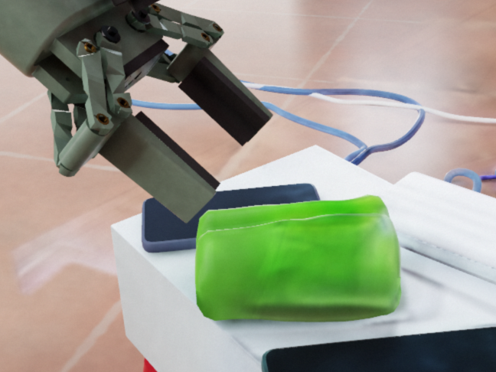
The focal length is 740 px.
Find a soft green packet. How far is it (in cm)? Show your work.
Position in the image: (341, 238)
Edges: (195, 273), (400, 253)
Apparent size = √((400 − 195)² + (273 − 253)²) = 206 px
Actual size ≈ 13.8 cm
Depth = focal length × actual size ÷ apparent size = 740 × 13.8 ÷ 206 = 49.6 cm
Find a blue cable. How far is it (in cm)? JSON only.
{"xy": [354, 157], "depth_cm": 145.8}
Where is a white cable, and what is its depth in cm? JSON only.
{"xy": [394, 105], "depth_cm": 167.5}
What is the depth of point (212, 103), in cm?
41.4
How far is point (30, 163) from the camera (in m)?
1.51
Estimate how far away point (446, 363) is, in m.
0.44
